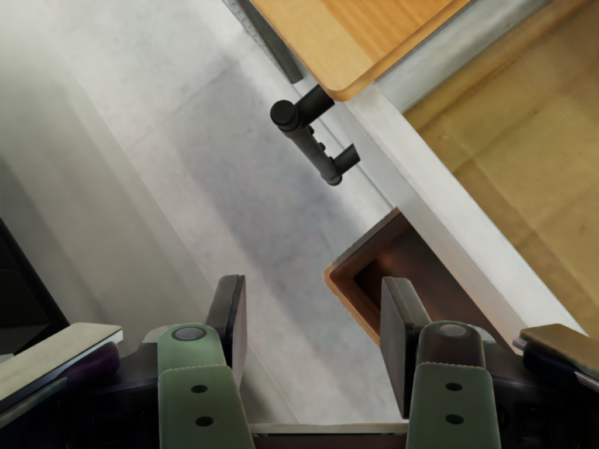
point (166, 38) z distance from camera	84.1 centimetres
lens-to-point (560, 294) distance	25.2 centimetres
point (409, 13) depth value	19.3 centimetres
